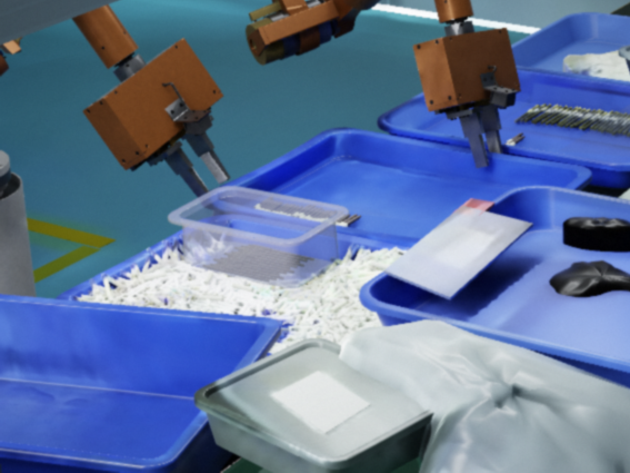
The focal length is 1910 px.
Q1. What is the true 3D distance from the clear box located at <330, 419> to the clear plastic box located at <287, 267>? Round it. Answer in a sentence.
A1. The segment joining the clear box located at <330, 419> and the clear plastic box located at <287, 267> has a length of 0.5 m.

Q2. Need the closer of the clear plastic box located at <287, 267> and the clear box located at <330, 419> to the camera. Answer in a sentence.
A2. Looking at the clear plastic box located at <287, 267> and the clear box located at <330, 419>, the camera sits closer to the clear box.

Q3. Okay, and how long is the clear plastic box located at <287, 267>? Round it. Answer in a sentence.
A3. The length of the clear plastic box located at <287, 267> is about 0.2 m.

